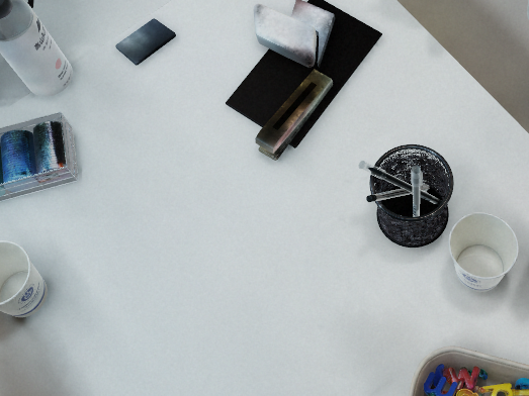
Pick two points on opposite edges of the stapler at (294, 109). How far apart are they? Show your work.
Physical span: about 12.3 cm
Edge pixels: (262, 153), (322, 73)
Apparent span = sqrt((322 - 262)^2 + (153 - 73)^2) = 100 px
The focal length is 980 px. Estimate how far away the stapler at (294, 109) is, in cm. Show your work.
Distance from the camera = focal length * physical span / apparent span = 980 * 12.3 / 100 = 120.5 cm
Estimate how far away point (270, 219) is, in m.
1.145
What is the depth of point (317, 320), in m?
1.087
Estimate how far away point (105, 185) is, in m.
1.178
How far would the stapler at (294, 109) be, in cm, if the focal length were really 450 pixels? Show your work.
Distance from the camera = focal length * physical span / apparent span = 450 * 12.3 / 100 = 55.4 cm
